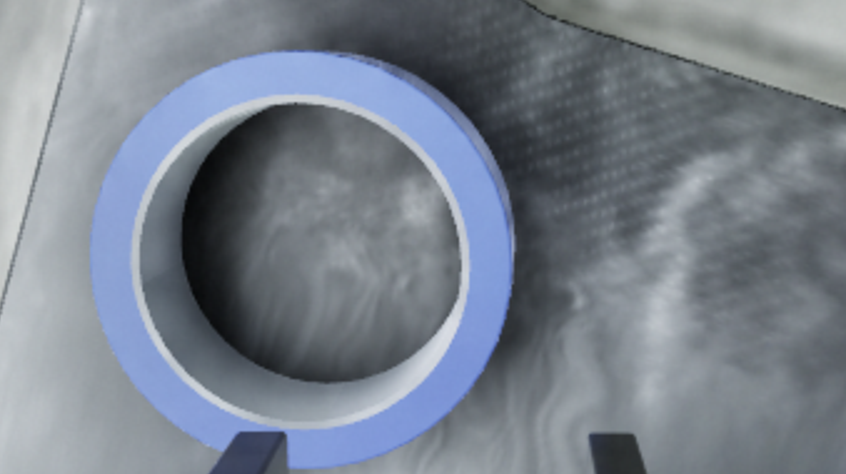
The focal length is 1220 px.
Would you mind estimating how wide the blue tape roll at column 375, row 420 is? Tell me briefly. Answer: About 10.5 cm across.
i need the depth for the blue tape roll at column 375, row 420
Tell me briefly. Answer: 30.6 cm, roughly.
